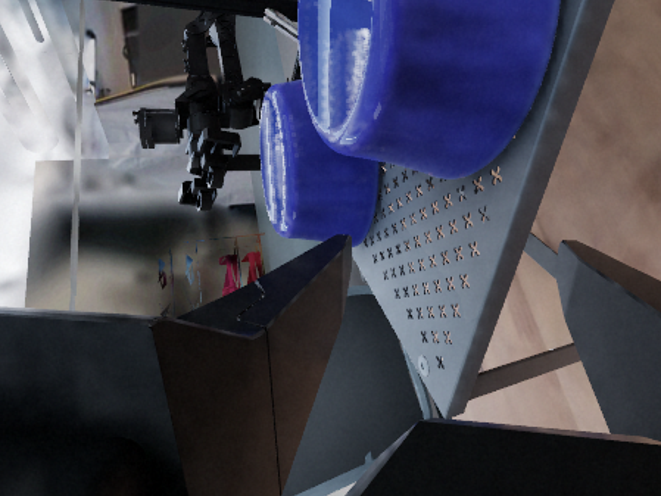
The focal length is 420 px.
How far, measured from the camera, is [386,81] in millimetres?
109

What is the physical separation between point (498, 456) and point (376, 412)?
124.7 centimetres

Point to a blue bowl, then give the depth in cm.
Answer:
[420, 66], 10.6 cm

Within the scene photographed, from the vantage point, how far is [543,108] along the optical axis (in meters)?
0.11

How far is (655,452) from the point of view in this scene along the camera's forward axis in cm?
2.3

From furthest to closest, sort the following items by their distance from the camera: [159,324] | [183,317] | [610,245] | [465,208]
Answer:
1. [610,245]
2. [465,208]
3. [183,317]
4. [159,324]

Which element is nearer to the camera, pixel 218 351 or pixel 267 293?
pixel 218 351

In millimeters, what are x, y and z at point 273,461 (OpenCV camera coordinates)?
(-8, 34, 77)

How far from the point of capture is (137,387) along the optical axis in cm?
4.8

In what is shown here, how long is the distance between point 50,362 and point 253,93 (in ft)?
2.75

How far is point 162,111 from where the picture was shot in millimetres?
793

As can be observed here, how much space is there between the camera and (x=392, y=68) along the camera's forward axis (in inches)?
4.20

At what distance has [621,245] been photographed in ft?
0.75

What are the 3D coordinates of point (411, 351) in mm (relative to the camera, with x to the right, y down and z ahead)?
(45, 52, 222)

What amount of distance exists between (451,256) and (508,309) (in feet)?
0.66

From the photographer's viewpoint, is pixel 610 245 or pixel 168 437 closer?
pixel 168 437

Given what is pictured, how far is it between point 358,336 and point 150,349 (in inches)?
49.48

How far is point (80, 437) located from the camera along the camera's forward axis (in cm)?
5.2
